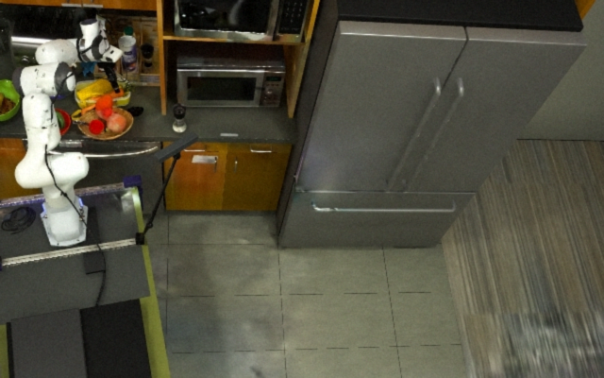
i need the depth for pixel (224, 17)
(in cm) A rough figure will do. Spell it out.

two hundred sixty-one centimetres

what depth is the wicker basket near (109, 135) at
(in cm) A rough figure will do. Spell it out.

three hundred four centimetres

Given pixel (340, 24) and pixel (222, 317), return the one farther from the camera.

pixel (222, 317)

Say the depth of the cabinet door near (264, 180). (in cm) A rough figure will do. Spell it out.

three hundred fifty-five centimetres

Pick the farther one: pixel (187, 76) or pixel (310, 231).

pixel (310, 231)

